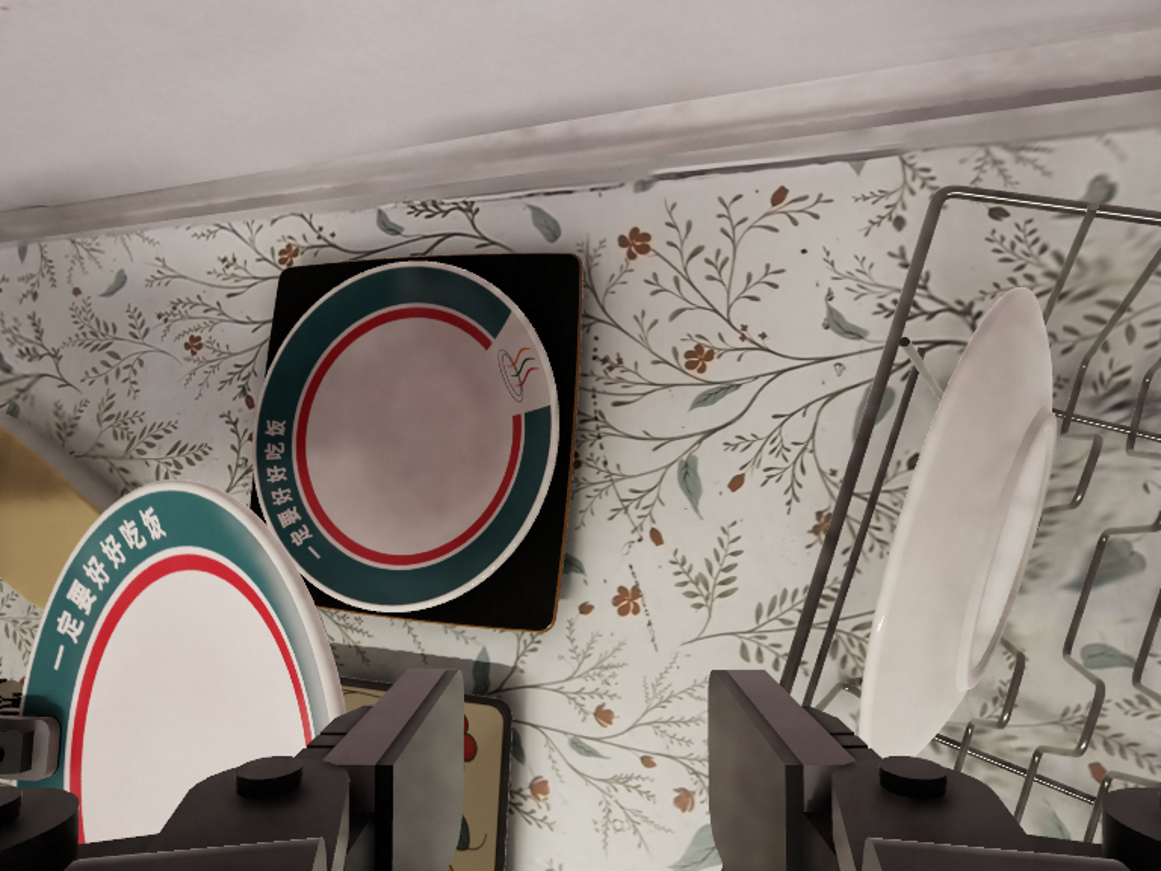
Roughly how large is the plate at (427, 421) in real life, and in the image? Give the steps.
Real size: about 19.6 cm
Opposite edges: (405, 261), (405, 610)
Size in the image = 610 - 261 = 349 px
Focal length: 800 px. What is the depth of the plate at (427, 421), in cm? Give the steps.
Distance from the camera = focal length * real size / size in the image = 800 * 19.6 / 349 = 44.9 cm
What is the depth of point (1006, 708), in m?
0.278
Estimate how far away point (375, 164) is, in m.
0.526
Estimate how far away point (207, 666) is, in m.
0.267
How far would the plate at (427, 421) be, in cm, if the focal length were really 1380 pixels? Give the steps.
Distance from the camera = focal length * real size / size in the image = 1380 * 19.6 / 349 = 77.5 cm
